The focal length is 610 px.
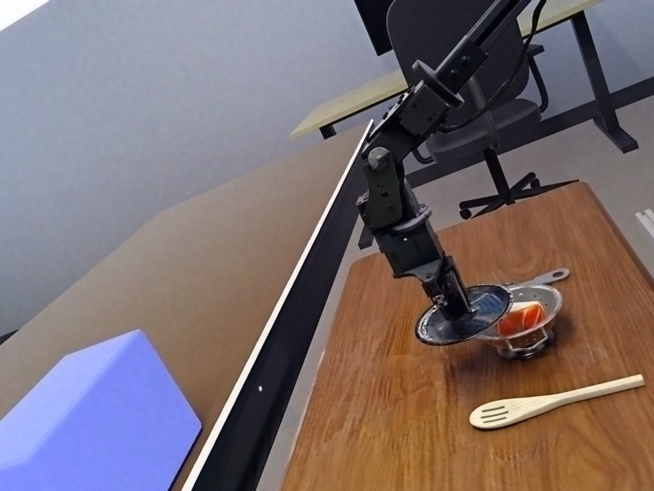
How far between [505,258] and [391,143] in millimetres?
361

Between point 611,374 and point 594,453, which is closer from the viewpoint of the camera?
point 594,453

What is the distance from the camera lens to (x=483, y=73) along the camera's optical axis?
2.37 metres

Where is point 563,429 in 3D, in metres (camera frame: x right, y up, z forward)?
(0.191, -0.149, 0.493)

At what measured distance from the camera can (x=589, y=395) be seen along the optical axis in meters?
0.51

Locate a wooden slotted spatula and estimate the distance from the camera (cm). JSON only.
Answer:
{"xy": [489, 410], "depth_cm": 54.7}

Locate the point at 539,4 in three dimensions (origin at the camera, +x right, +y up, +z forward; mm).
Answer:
(163, 185, 470)

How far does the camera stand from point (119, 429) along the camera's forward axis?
460 mm

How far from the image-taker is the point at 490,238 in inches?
34.85

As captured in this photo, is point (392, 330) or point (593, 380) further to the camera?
point (392, 330)

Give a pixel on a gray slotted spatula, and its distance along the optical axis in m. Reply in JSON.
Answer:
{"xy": [542, 281], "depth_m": 0.706}

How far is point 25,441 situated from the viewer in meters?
0.41

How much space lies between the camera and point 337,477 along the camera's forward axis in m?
0.56

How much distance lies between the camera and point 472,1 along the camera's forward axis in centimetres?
224.4

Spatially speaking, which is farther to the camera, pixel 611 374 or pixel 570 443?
pixel 611 374

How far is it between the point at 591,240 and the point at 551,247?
4.9cm

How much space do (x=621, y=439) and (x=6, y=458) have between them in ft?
1.42

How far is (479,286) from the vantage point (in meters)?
0.61

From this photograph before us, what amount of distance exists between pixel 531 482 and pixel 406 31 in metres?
2.07
